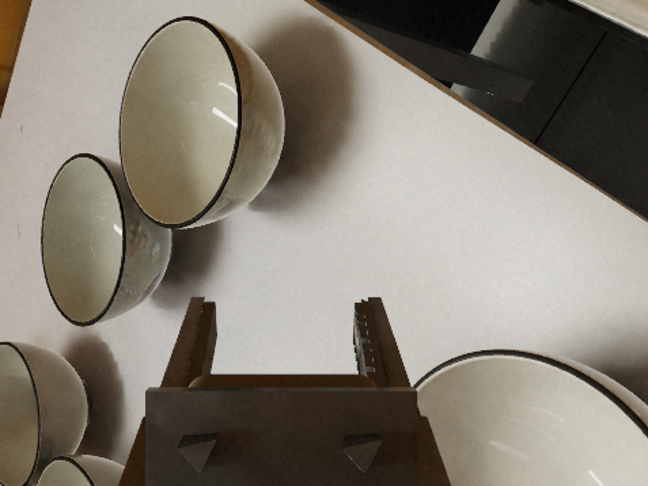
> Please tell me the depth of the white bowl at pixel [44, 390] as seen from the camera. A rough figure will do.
Roughly 50 cm.
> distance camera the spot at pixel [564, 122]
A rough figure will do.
Roughly 107 cm.
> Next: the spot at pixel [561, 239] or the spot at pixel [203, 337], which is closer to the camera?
The spot at pixel [203, 337].
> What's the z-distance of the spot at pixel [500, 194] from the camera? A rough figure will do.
Roughly 31 cm.
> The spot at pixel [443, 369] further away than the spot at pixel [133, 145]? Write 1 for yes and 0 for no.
0
